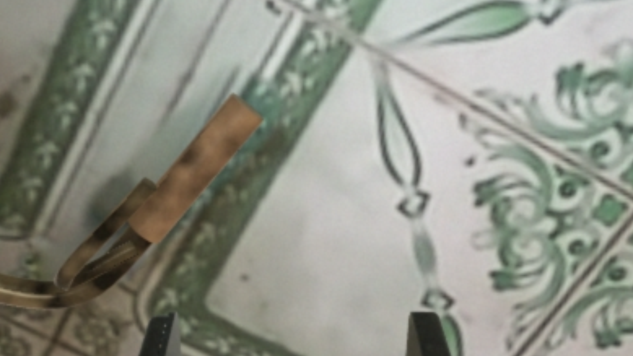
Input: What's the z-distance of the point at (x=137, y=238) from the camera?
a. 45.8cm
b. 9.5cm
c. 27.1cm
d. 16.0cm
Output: a
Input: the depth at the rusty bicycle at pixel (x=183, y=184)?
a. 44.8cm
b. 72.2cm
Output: a
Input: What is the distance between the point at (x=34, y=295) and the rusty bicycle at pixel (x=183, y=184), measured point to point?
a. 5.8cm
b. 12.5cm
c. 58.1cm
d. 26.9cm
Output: b
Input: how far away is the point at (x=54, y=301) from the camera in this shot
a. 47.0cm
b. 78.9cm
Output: a
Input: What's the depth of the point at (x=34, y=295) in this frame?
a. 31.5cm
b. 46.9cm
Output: b
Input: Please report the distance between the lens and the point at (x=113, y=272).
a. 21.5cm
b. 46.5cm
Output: b
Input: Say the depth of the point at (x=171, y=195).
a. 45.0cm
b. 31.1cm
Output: a
